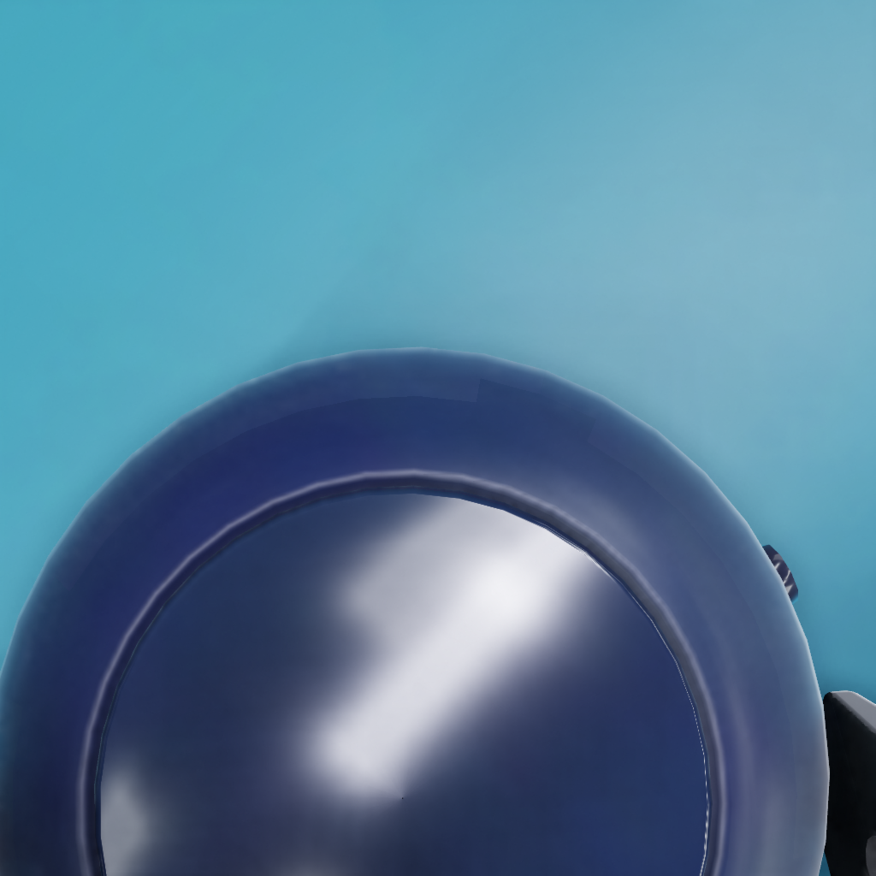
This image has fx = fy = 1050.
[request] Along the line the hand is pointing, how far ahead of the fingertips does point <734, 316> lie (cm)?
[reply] Estimated 3.8 cm.
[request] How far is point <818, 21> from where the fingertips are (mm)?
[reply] My estimate: 107 mm.
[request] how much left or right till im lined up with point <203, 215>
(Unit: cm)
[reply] Roughly 2.6 cm left.
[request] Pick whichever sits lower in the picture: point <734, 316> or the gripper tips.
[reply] The gripper tips are lower in the picture.
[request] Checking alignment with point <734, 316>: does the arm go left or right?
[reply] Right!
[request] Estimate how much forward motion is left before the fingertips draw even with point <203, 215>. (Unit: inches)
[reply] Close to 1.8 in.
